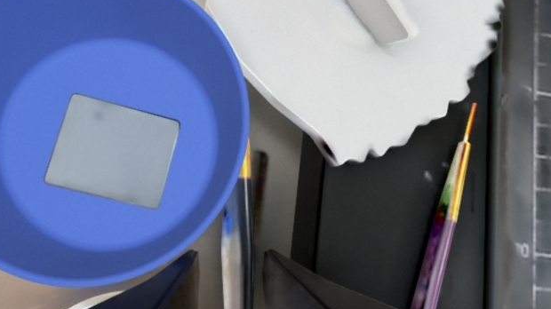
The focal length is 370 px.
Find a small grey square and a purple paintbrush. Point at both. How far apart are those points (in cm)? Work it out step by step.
Small grey square: at (108, 137), depth ~ 11.7 cm
Purple paintbrush: at (441, 245), depth ~ 10.4 cm
Offset across the image ~ 10.4 cm
Depth offset = 11.7 - 10.4 = 1.3 cm
Distance = sqrt(offset across the image**2 + depth offset**2) = sqrt(10.4**2 + 1.3**2) = 10.5 cm
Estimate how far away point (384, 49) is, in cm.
10.8
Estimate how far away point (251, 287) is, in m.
0.114
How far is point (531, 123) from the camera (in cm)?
11.5
